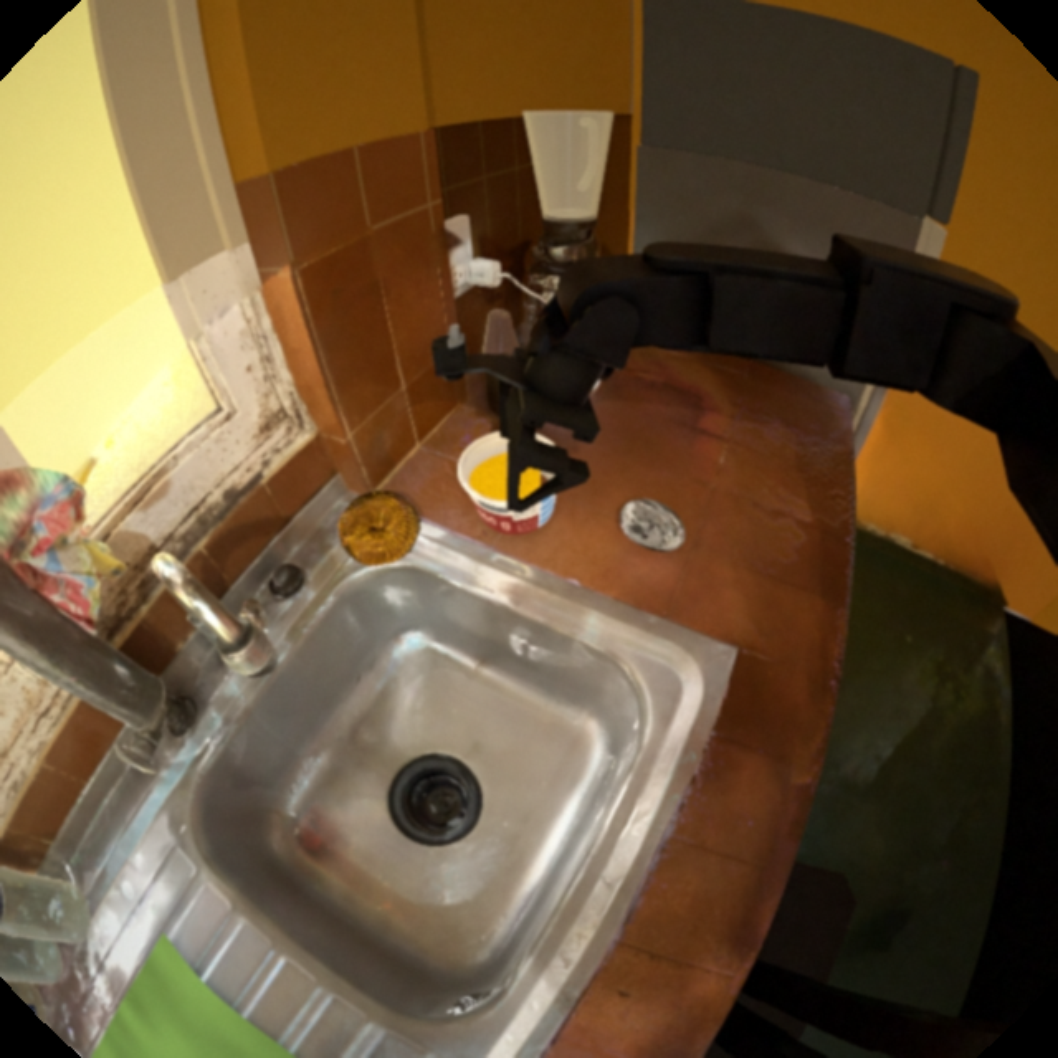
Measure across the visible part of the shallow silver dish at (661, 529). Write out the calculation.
True size: about 7.6 cm
Opposite edges: (621, 510), (684, 541)
Size in the image = sqrt((684 - 621)^2 + (541 - 510)^2) = 70 px
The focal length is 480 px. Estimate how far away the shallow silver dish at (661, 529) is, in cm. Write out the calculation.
Distance from the camera = focal length * true size / size in the image = 480 * 7.6 / 70 = 52.1 cm
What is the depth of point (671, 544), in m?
0.497
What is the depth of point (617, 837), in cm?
33.9
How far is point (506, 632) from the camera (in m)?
0.525
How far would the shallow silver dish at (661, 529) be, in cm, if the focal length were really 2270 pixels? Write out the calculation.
Distance from the camera = focal length * true size / size in the image = 2270 * 7.6 / 70 = 246.5 cm
